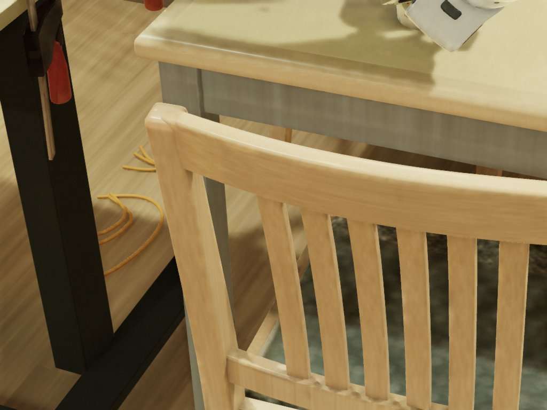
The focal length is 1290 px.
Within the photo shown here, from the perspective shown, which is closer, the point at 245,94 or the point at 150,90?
the point at 245,94

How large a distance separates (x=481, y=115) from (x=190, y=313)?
0.37 meters

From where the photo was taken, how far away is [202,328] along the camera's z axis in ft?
4.46

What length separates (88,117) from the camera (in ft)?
9.21

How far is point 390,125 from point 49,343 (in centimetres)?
98.4

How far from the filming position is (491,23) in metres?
1.48

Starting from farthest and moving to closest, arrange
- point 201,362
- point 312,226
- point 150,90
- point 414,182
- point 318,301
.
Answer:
point 150,90 → point 201,362 → point 318,301 → point 312,226 → point 414,182

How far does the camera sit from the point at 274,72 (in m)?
1.44

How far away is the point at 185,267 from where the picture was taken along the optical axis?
1300 millimetres

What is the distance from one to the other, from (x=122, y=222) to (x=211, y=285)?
1.20m

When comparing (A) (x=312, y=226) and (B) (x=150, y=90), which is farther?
(B) (x=150, y=90)

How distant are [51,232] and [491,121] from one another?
0.74m

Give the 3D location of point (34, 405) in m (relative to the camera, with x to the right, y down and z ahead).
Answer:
(-0.390, 0.327, 2.098)

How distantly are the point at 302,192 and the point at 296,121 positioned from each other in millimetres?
388

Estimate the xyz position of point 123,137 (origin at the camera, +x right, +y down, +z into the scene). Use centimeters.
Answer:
(-32.0, -14.4, 273.7)

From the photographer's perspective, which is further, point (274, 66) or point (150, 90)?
point (150, 90)

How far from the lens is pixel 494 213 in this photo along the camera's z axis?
1063mm

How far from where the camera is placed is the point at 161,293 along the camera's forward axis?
2.14m

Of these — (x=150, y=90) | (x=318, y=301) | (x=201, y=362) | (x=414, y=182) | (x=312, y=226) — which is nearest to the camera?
(x=414, y=182)

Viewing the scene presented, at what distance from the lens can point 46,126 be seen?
5.008 feet

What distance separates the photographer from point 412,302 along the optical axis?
1.20 m

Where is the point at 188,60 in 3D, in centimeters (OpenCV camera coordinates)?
(-9.7, -16.6, 147.7)

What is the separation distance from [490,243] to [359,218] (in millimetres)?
597
